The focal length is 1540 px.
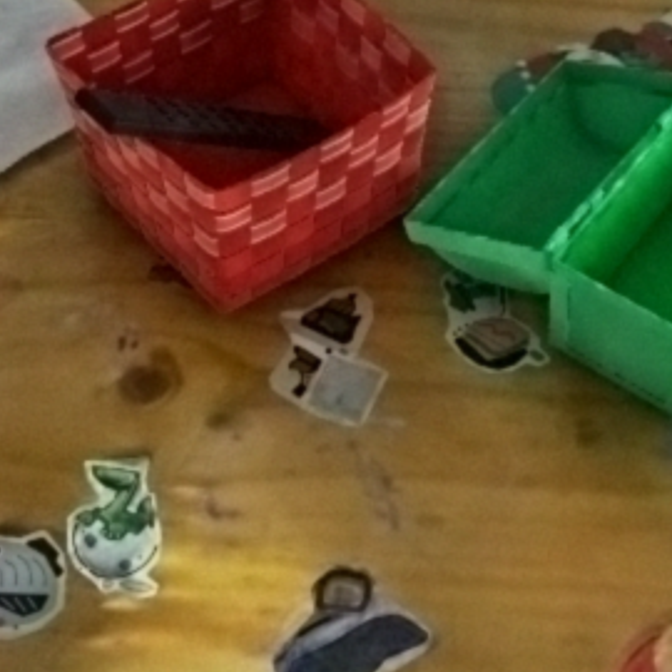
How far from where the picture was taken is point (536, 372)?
674mm

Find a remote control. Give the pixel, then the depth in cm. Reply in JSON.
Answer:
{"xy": [207, 128], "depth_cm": 65.9}

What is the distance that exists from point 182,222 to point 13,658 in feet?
0.63

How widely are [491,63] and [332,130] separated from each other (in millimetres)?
98

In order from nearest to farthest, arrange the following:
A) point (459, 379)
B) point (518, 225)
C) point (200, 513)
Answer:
point (200, 513) → point (459, 379) → point (518, 225)

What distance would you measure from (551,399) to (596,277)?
0.205 ft

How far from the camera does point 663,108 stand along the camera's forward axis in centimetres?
71.7

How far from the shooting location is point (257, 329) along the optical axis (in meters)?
0.69

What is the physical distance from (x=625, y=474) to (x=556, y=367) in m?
0.06

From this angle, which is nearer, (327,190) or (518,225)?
(327,190)

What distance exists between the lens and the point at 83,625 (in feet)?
1.97

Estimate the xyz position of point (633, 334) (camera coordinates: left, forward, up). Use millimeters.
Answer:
(-123, 636, 1)

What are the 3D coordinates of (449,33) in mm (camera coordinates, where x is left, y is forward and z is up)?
(-60, 805, 159)

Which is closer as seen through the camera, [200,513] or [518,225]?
[200,513]

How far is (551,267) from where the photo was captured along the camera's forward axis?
0.64m

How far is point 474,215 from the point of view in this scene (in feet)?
2.34

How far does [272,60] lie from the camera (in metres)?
0.77

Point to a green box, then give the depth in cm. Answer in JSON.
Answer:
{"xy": [576, 185], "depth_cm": 73.2}

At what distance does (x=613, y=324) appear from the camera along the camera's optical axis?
64.1 centimetres
